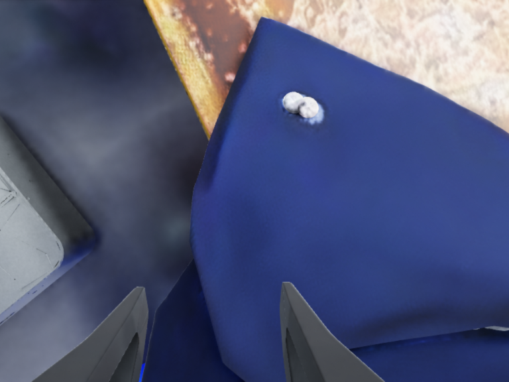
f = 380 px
how far the spot at (184, 276) from gripper fingers
Measured from the fingertips, the spot at (184, 276) is 21.7 centimetres away.

how far the spot at (488, 71) from gripper fingers
Measured from the fingertips, the spot at (488, 71) is 28.1 centimetres away.

